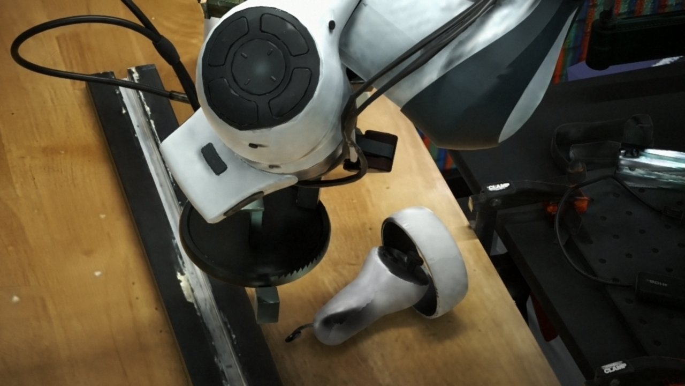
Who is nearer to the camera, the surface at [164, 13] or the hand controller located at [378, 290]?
the hand controller located at [378, 290]
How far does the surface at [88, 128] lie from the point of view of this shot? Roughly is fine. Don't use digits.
one hundred fifty-two centimetres
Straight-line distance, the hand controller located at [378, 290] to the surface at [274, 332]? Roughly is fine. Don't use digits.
nine centimetres
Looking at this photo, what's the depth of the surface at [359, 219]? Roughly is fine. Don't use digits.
one hundred forty-four centimetres
